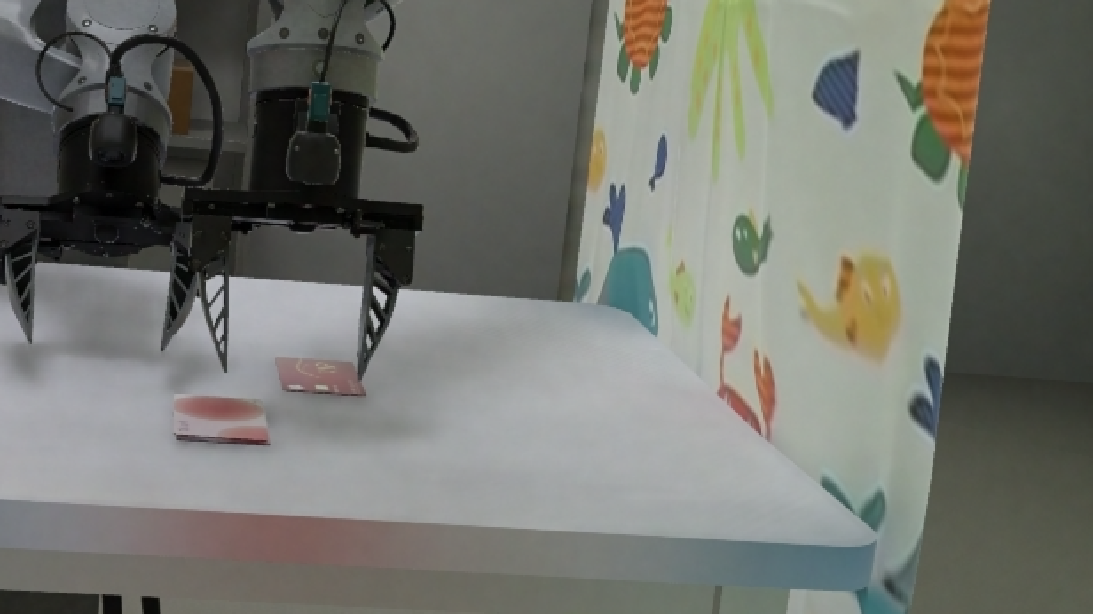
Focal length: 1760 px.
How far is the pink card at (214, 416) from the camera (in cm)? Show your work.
True size ≈ 5.4 cm
Endpoints: (173, 414), (265, 420)
Size in the image = √((265 − 173)² + (420 − 414)²) = 92 px
Distance from the camera = focal length × true size ÷ size in the image = 1760 × 5.4 ÷ 92 = 103.3 cm
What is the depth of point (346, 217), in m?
1.028
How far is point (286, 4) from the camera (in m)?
1.018
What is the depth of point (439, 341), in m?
1.311
